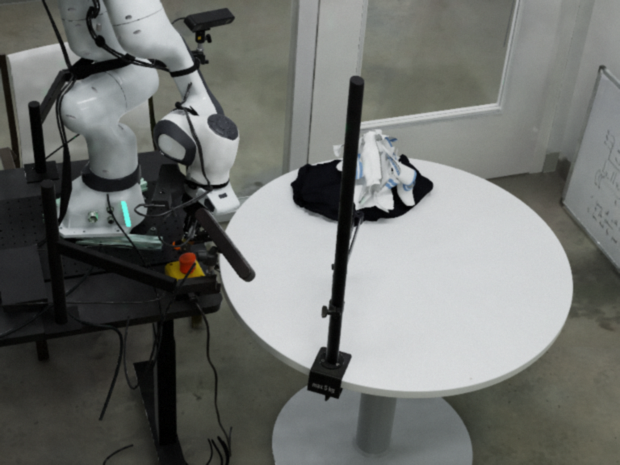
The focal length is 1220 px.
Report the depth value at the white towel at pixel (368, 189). 315 cm
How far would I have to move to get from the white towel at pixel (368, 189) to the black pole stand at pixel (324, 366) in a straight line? 56 cm
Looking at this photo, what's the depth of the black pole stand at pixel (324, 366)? 280 cm
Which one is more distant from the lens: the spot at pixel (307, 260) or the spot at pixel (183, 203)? The spot at pixel (307, 260)
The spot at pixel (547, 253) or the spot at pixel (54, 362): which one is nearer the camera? The spot at pixel (547, 253)
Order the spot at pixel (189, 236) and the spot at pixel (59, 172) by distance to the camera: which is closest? The spot at pixel (189, 236)
